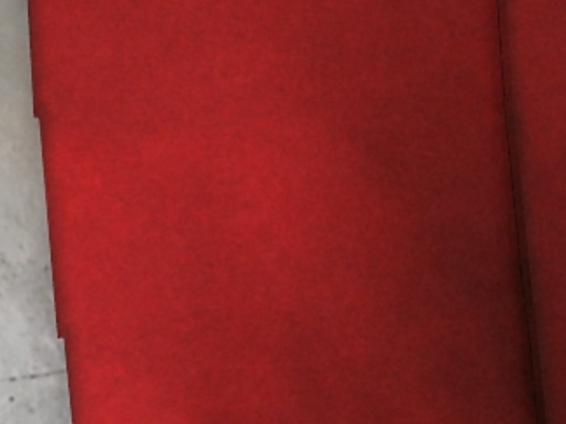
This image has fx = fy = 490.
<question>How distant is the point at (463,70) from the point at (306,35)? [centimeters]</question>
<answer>5.7</answer>
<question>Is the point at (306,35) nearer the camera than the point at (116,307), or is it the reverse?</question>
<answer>point at (116,307)</answer>
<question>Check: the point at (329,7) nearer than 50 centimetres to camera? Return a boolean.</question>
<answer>true</answer>
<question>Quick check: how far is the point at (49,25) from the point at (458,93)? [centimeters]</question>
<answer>13.8</answer>
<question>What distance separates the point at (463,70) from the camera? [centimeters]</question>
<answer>19.2</answer>
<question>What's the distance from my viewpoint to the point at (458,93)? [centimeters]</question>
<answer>19.0</answer>
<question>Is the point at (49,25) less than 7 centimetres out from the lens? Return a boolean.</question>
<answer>false</answer>
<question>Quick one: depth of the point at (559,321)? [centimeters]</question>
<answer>18.5</answer>
